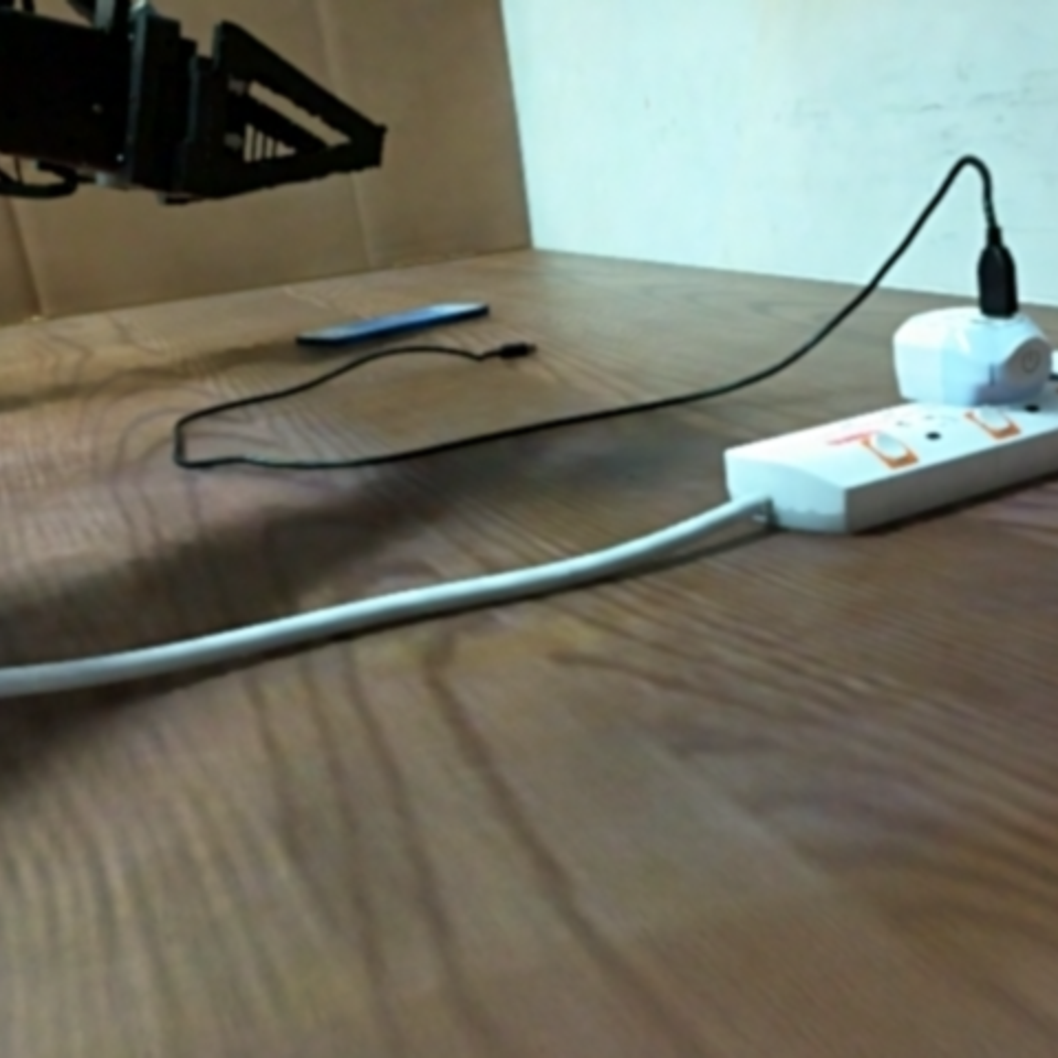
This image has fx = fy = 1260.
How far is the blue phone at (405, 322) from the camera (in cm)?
107.4
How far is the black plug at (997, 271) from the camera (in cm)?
52.0
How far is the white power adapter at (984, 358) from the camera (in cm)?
52.6
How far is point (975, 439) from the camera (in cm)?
50.0
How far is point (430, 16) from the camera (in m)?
1.566
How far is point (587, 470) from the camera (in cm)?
59.8
